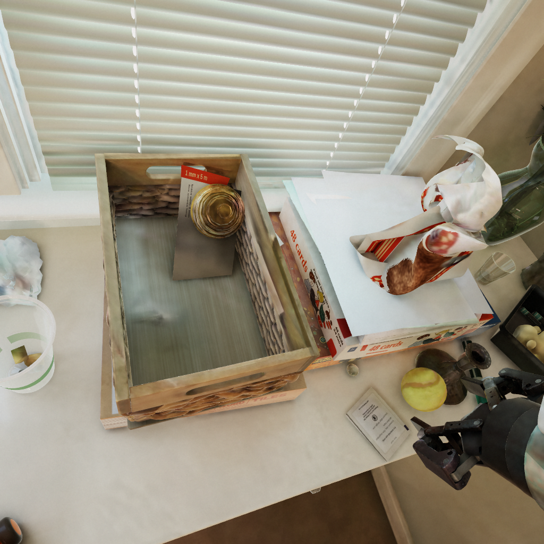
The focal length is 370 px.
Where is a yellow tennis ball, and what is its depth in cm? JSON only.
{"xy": [423, 380], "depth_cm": 52.6}
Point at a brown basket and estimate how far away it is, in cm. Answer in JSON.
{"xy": [203, 319], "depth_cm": 47.9}
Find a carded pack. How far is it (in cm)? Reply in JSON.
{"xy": [215, 213], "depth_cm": 49.8}
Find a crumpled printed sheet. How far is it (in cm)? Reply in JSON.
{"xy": [450, 220], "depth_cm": 42.5}
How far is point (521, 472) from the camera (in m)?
0.283
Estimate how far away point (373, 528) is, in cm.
140.9
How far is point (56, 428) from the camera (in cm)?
42.9
